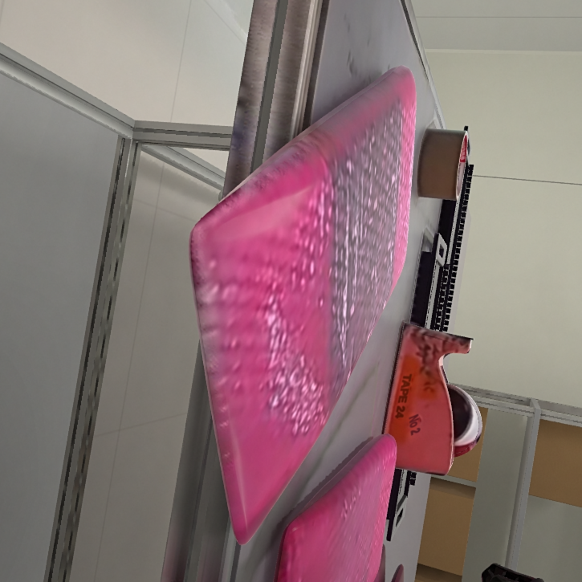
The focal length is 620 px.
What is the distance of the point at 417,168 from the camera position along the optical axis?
0.794 meters

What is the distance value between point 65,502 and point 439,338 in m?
0.870

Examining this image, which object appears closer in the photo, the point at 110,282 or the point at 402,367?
the point at 402,367

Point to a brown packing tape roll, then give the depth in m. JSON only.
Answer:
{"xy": [443, 157], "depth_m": 0.781}

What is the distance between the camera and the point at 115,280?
129.8 cm

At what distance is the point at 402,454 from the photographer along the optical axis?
82.9 centimetres

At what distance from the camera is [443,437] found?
2.699 feet

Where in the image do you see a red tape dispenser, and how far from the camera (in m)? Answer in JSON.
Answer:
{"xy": [420, 407], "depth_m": 0.831}

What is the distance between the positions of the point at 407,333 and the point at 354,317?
44.4 centimetres

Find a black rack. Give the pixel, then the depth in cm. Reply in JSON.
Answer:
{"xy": [422, 298], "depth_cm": 92.7}

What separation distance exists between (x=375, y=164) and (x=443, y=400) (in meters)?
0.498

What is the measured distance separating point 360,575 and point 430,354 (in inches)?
12.46

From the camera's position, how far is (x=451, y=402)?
84.1 cm

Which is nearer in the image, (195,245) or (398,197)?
(195,245)

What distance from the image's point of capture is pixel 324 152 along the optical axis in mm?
326

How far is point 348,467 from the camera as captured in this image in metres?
0.591

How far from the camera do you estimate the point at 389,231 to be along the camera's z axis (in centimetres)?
48.9

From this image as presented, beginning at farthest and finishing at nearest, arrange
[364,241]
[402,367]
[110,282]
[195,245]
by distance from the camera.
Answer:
[110,282] → [402,367] → [364,241] → [195,245]

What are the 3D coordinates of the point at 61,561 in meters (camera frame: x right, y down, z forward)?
(-0.466, 0.549, 1.267)

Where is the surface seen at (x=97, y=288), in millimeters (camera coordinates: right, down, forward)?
(-400, -5, 1286)

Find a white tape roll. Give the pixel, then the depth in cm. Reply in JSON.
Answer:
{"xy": [469, 425], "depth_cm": 83.2}
